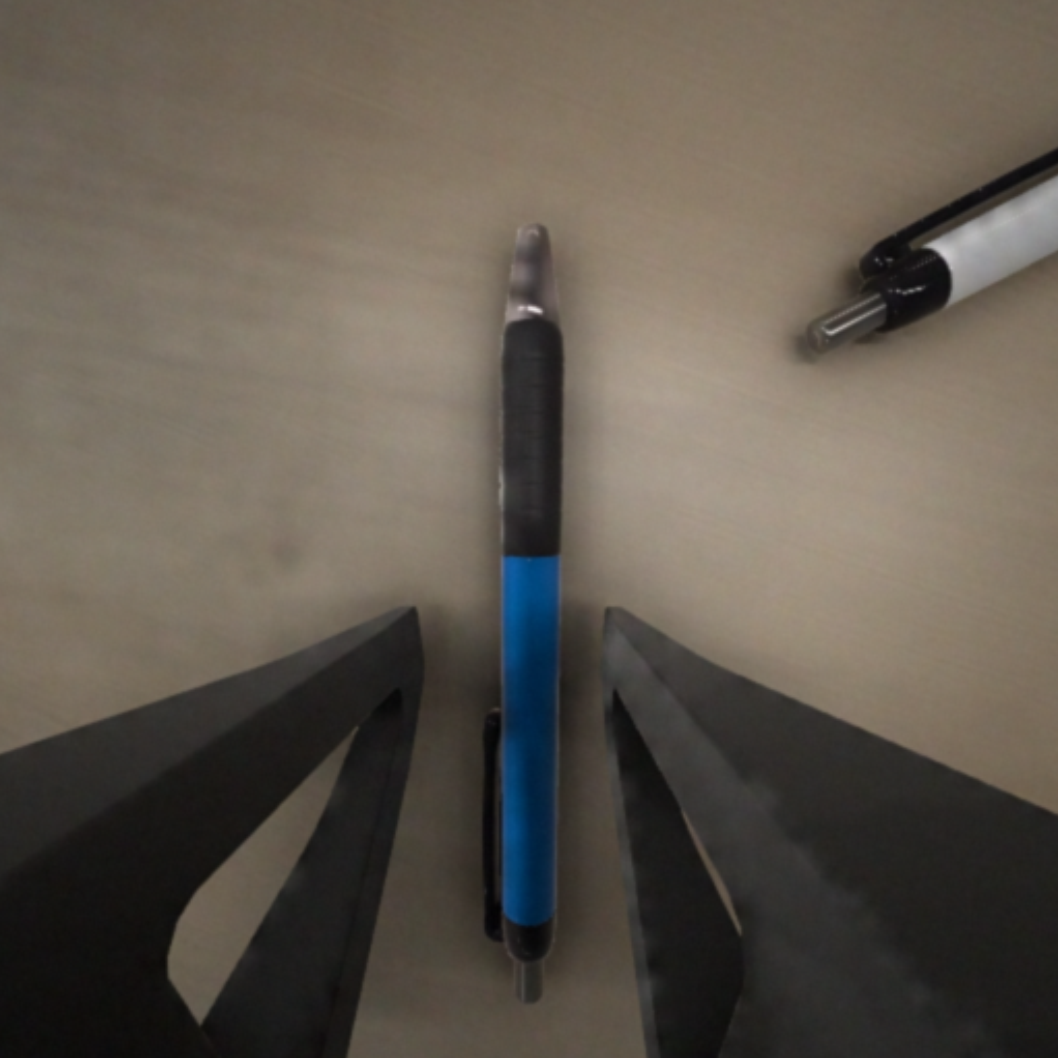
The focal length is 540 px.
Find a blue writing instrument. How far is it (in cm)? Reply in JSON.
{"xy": [526, 375], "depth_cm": 8.7}
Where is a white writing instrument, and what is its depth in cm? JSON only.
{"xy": [909, 295], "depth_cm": 8.5}
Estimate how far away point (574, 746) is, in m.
0.108
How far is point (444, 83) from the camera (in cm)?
9.0
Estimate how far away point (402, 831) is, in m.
0.111
